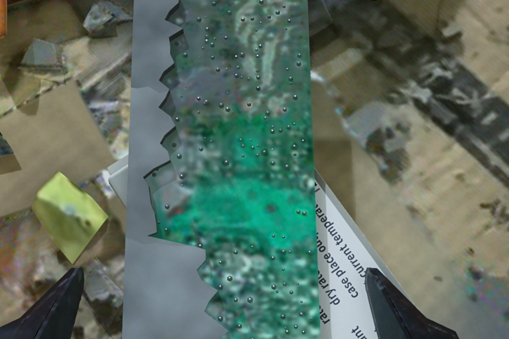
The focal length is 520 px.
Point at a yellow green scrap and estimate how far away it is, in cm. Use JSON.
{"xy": [73, 219], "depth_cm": 20.4}
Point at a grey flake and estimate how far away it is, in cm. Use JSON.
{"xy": [34, 56], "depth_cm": 21.8}
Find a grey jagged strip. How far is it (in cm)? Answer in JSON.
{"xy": [166, 285], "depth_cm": 16.4}
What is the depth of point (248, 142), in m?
0.18
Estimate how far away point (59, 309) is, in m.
0.14
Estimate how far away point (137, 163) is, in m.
0.17
